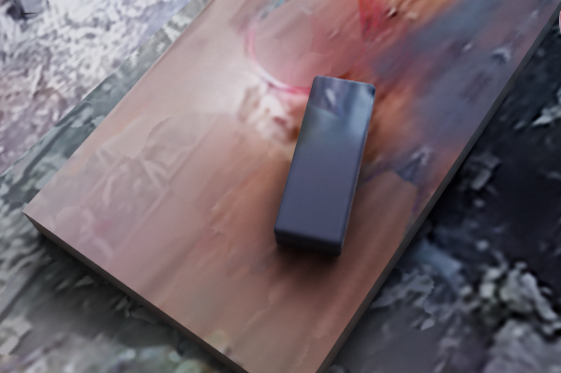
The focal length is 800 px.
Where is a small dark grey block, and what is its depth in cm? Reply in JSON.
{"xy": [310, 201], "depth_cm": 34.6}
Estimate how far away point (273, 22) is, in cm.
41.8
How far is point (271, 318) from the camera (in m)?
0.337
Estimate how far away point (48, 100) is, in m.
1.339
